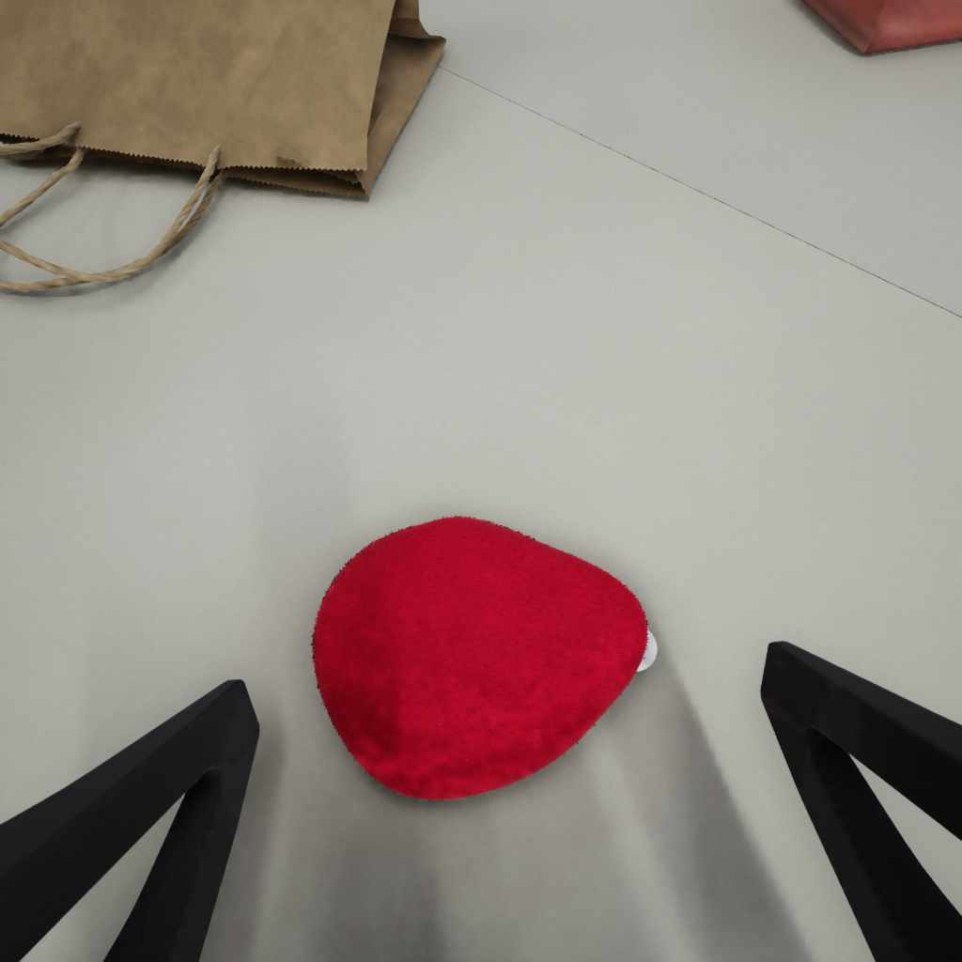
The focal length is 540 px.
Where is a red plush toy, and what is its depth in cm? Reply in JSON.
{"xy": [434, 671], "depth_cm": 10.5}
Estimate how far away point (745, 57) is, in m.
0.297
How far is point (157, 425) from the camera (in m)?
0.189
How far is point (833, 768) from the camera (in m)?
0.087
